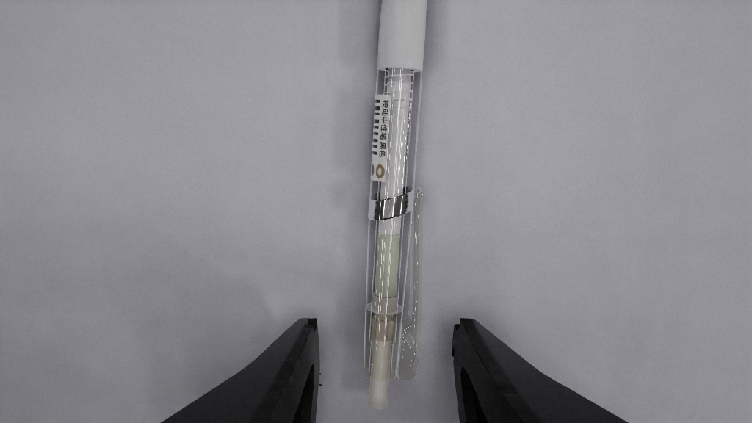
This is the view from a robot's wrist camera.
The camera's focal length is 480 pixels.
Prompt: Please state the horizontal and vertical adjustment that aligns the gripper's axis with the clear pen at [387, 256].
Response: Right: 0cm and up: 2cm.

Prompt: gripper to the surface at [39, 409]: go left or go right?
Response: Left.

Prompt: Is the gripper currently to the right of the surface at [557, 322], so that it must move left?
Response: No.

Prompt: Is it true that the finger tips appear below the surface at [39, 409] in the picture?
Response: No.

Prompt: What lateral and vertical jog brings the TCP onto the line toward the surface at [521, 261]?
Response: Right: 4cm and up: 1cm.

